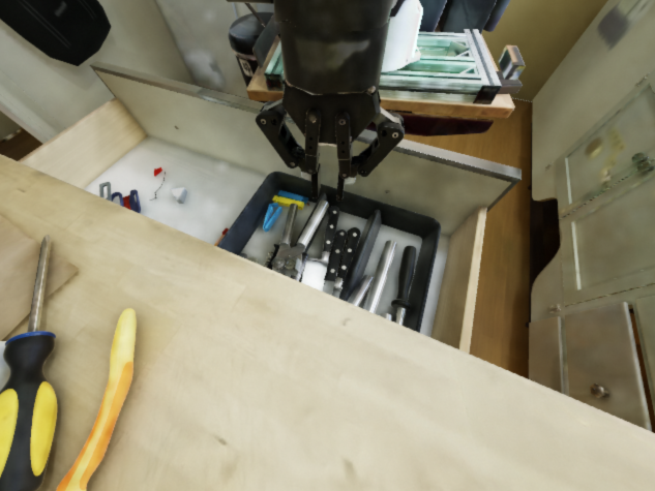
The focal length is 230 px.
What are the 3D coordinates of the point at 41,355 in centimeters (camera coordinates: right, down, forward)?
(-19.9, 7.6, 15.7)

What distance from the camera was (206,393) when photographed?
156 millimetres

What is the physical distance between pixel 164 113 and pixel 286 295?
535 mm

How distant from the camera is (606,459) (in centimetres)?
13.7

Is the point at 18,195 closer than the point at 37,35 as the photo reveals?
Yes

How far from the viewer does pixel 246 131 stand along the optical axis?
1.387 ft

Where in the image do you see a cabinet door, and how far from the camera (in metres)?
(605, 162), 0.817 metres

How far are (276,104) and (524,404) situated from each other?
11.56 inches

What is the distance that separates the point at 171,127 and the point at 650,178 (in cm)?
130.2

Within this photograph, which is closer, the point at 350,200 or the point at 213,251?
the point at 213,251

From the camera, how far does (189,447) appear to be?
5.61 inches

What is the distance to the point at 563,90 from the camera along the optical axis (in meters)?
1.25

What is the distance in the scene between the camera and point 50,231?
0.22 meters

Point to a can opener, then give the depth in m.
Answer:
(295, 264), 0.347 m

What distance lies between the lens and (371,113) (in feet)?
0.61

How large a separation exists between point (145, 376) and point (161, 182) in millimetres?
483

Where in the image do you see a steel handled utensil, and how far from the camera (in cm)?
[382, 275], 35.9 cm

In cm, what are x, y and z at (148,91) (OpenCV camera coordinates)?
(-35.1, -30.2, 44.2)

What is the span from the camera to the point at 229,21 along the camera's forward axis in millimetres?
1428

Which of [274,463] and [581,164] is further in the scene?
[581,164]
